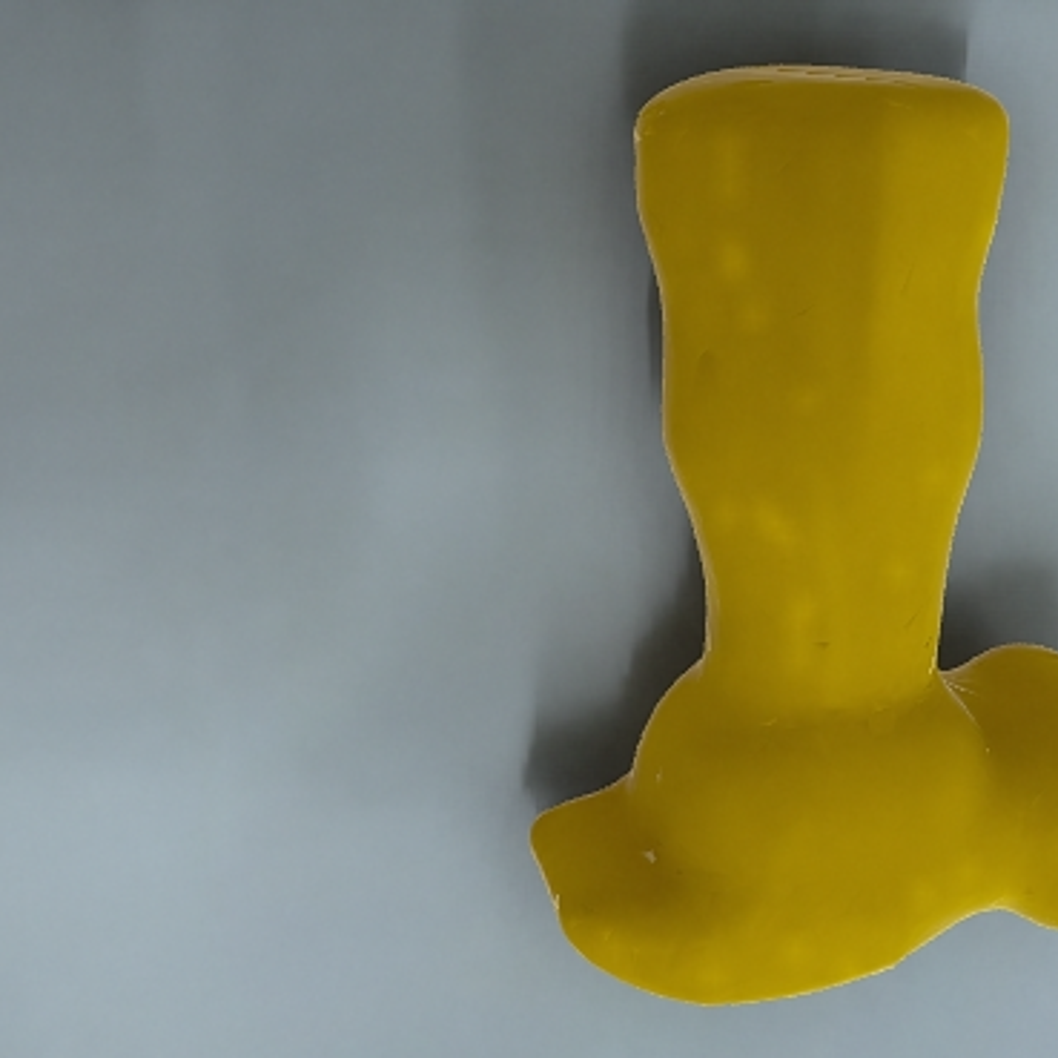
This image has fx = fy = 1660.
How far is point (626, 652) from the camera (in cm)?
21.7
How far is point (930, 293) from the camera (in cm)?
17.5
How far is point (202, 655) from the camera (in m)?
0.200
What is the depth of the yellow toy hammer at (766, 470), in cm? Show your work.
Actual size ≈ 10.7 cm
Edges: (684, 80), (873, 974)
Size in pixels = sqrt((873 - 684)^2 + (974 - 80)^2) = 914 px
Distance from the camera = focal length * actual size / size in pixels = 1660 * 10.7 / 914 = 19.4 cm
